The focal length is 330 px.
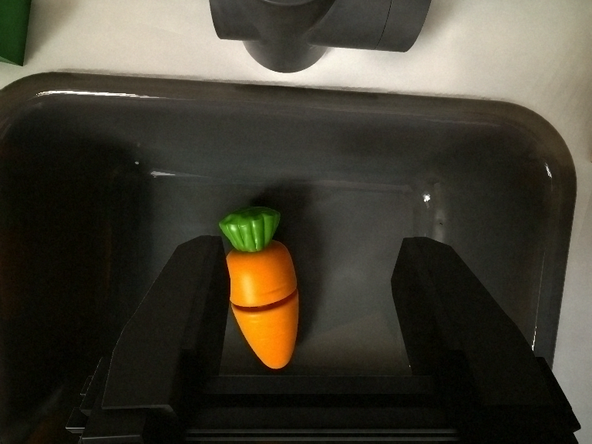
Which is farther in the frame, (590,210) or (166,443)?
(590,210)

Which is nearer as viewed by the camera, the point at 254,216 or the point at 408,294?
the point at 408,294

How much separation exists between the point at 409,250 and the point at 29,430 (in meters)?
0.184

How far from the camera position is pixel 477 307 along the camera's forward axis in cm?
7.4

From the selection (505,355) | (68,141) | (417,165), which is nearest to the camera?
(505,355)

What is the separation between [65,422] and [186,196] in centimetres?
12.7

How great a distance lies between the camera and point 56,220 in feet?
0.514

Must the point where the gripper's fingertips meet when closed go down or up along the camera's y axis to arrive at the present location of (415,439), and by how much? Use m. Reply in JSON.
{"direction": "down", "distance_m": 0.034}

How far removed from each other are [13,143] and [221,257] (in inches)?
4.28

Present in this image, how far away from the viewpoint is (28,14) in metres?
0.125

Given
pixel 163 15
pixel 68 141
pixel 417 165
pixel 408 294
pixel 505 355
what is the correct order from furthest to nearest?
pixel 417 165, pixel 68 141, pixel 163 15, pixel 408 294, pixel 505 355

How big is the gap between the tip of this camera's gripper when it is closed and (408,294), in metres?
0.029

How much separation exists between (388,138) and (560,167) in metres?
0.067

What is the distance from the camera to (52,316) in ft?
0.518

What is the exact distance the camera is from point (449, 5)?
12.8cm

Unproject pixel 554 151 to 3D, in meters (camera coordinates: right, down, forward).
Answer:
(0.101, -0.027, 0.129)

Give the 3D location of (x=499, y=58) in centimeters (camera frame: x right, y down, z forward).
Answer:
(8.0, -6.5, 13.1)

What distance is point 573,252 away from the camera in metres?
0.140

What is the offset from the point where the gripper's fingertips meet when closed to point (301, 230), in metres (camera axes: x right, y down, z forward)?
(-0.001, -0.006, 0.097)

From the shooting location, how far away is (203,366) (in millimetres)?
71

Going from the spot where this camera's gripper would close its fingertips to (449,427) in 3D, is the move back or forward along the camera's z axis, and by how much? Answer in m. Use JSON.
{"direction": "back", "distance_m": 0.037}

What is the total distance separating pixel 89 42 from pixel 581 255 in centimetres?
21.7

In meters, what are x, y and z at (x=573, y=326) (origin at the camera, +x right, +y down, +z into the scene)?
(0.120, 0.045, 0.143)

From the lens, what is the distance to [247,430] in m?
0.064

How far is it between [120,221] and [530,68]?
0.696 feet

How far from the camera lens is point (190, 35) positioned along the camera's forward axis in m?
0.128

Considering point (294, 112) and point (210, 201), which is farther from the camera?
point (210, 201)
